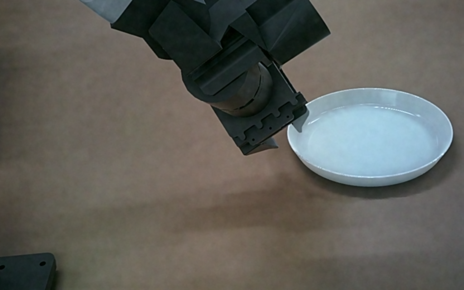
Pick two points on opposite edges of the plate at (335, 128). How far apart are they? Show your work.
True span ~ 18.4 cm
Edges: (287, 137), (452, 137)
Apparent span = 452 - 287 = 165 px
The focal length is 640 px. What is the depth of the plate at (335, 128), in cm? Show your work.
Distance from the camera = focal length * true span / apparent span = 640 * 18.4 / 165 = 71.4 cm
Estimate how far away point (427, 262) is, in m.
0.588
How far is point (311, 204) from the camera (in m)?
0.673
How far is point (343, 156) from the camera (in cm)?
73.2
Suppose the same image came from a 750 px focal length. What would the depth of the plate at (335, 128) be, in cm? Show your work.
Distance from the camera = focal length * true span / apparent span = 750 * 18.4 / 165 = 83.6 cm
